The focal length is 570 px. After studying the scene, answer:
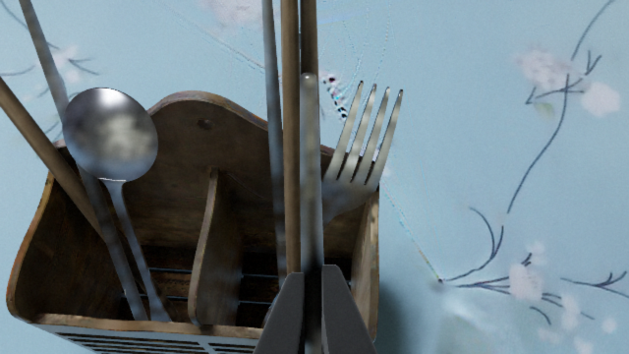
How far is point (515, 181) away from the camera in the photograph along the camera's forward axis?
40.1 cm

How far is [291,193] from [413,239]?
180mm

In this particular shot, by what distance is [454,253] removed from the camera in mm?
378

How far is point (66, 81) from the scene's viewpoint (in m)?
0.43

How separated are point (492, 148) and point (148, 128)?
27.6 centimetres

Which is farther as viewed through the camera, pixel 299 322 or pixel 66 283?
pixel 66 283

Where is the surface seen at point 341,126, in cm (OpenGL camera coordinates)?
(2.0, 3.7, -41.7)

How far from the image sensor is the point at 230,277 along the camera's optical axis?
0.31m

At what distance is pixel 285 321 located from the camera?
0.10 m

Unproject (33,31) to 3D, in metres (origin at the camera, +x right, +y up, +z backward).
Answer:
(-0.094, 0.049, -0.191)

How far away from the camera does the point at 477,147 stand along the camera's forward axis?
1.352 feet

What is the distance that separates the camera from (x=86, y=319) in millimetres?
239

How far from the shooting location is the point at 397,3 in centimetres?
46.2

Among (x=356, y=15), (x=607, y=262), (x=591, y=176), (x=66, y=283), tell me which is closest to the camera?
(x=66, y=283)

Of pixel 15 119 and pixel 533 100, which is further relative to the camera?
pixel 533 100

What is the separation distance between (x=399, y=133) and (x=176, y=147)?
0.22 metres

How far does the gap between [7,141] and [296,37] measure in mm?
316
